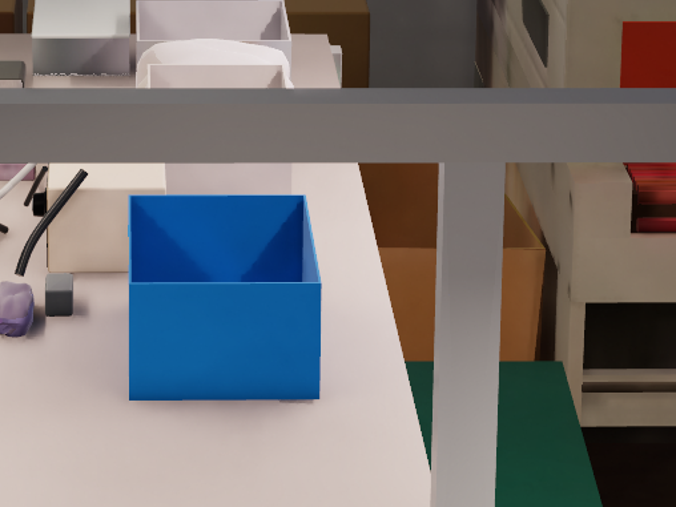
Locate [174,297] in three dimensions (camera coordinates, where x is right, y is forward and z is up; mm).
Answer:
(-135, 2857, -36)

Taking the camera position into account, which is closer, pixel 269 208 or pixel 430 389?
pixel 269 208

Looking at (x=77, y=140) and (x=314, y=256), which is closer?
(x=77, y=140)

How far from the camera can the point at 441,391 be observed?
1727mm

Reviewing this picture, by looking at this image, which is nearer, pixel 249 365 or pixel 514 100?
pixel 514 100

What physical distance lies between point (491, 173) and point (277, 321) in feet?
3.886

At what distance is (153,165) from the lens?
326.4 centimetres

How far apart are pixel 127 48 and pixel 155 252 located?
33.01 inches

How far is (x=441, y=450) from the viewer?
1736mm

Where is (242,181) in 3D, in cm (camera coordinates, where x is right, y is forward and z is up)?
(-9.3, 337.4, 7.0)

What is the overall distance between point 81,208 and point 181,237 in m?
0.129

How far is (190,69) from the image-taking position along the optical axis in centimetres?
352.5

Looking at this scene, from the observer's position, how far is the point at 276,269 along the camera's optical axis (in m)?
3.128

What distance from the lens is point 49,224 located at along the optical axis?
316.5cm

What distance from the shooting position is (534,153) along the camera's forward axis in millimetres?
1693

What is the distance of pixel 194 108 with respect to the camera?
5.498 feet

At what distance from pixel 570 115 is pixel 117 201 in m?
1.540
